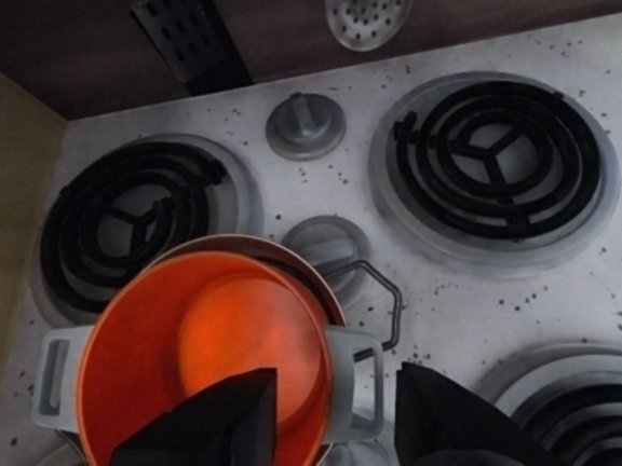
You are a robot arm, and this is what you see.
Is the slotted spatula at (193, 31) located more distant from the camera compared to the spot at pixel (488, 208)?
1) No
2) Yes
2) Yes
Is the spot at pixel (140, 297) located more distant from the camera compared to the stove knob at (314, 122)?
1) No
2) Yes
1) No
Is the spot at pixel (295, 330) located more distant from the camera compared to the spot at pixel (366, 184)?
1) No
2) Yes
1) No
Is the silver metal utensil at (357, 43) located more distant from the camera compared to the spot at pixel (611, 236)?
1) No
2) Yes
2) Yes
Is the spot at pixel (274, 311) located more distant from the camera compared to the spot at pixel (168, 60)?
1) Yes
2) No
2) No
Give the 3D distance separating the slotted spatula at (193, 31) and the stove knob at (314, 122).
1) 0.225 metres
2) 0.076 metres
3) 0.044 metres
4) 0.131 metres
2) 0.076 metres
